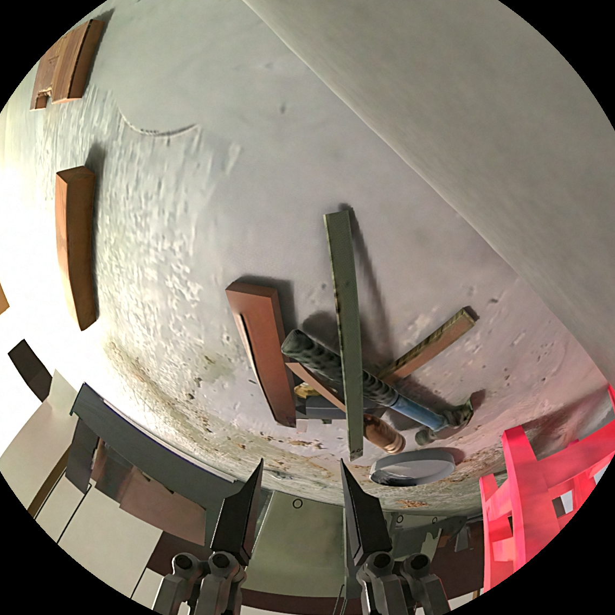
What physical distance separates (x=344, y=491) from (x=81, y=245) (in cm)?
41.7

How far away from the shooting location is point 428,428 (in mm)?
300

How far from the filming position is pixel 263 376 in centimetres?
27.6

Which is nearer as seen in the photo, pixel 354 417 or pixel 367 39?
pixel 367 39

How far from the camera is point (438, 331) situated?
0.685 ft

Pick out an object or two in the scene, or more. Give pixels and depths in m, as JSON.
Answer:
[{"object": "green thin strip", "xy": [337, 239], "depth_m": 0.173}, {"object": "long brown wooden block", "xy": [78, 219], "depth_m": 0.206}, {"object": "reddish-brown batten", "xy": [266, 363], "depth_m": 0.261}]

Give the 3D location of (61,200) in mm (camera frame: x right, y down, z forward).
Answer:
(-313, -128, 169)

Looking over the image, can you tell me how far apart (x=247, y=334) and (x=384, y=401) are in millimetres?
164

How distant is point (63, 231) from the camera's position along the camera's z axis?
0.638 feet

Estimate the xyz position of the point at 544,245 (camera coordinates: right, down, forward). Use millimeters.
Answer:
(35, -8, 23)

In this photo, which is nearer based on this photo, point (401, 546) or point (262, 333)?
point (262, 333)

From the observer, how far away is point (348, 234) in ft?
0.58

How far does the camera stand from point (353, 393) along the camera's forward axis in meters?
0.22

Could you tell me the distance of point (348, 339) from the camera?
0.20 m

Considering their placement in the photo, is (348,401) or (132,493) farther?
(132,493)

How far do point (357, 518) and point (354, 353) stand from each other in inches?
5.78

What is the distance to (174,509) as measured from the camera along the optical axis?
0.68 meters

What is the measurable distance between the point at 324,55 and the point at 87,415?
1262 millimetres
